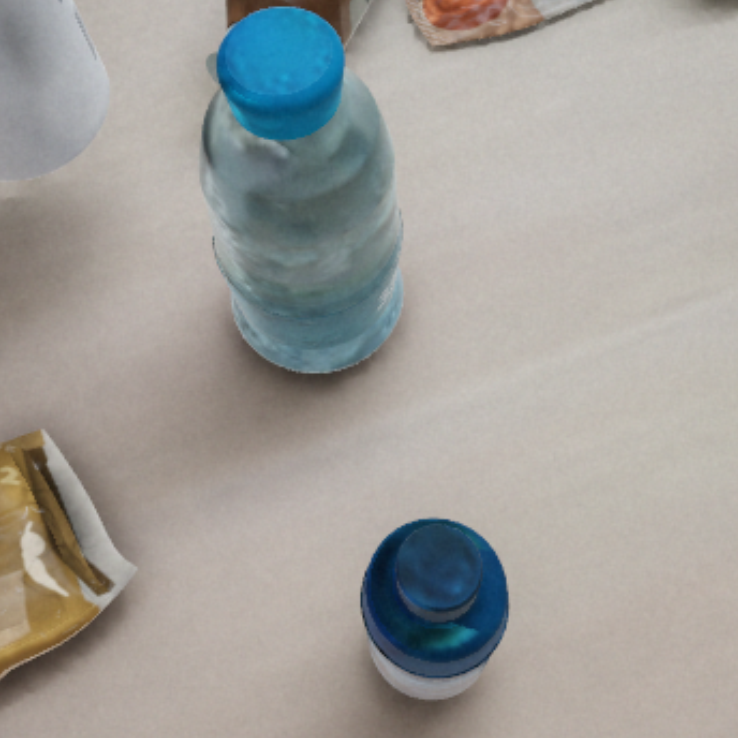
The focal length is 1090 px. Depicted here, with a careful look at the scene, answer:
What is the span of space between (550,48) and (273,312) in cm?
19.9

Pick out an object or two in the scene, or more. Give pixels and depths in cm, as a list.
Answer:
- pale blue bottle [271, 219]: 32.2 cm

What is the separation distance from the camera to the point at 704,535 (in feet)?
1.327

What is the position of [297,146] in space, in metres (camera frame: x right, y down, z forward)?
(-0.021, -0.063, 0.305)

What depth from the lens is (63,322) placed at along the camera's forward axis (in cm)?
44.0

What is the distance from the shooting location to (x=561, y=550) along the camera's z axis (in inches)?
15.88

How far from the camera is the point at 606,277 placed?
442 mm

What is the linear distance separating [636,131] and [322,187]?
204 millimetres

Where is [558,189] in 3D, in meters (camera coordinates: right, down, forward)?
(0.078, -0.075, 0.457)

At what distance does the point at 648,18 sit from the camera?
48.8cm

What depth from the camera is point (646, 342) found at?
0.432m

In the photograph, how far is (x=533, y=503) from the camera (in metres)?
0.410

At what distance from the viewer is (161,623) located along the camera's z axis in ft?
1.301
